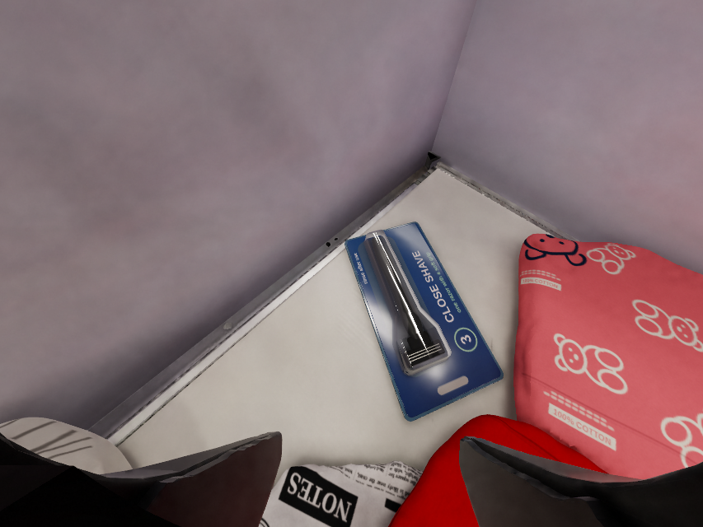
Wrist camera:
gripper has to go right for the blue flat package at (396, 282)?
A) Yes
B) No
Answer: A
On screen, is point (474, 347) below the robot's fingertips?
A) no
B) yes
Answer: A
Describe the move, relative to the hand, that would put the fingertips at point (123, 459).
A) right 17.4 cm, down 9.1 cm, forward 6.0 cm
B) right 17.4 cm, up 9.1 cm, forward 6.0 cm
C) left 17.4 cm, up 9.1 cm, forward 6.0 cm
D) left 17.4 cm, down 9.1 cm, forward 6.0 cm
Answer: D
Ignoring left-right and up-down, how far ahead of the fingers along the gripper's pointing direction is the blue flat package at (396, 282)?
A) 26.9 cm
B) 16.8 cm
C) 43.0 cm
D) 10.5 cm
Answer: B
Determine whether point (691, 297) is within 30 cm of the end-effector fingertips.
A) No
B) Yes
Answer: A
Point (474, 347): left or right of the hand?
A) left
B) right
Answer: B
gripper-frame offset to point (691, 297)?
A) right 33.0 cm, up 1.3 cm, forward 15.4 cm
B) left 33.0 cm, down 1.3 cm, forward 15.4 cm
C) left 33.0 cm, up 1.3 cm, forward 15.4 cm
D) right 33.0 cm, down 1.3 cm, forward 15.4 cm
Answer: D
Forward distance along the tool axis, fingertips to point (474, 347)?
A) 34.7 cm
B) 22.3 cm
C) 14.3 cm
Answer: C
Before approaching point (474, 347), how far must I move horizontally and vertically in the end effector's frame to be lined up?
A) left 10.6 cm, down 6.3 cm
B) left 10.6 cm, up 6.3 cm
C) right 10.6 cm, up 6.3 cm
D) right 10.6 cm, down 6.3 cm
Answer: D
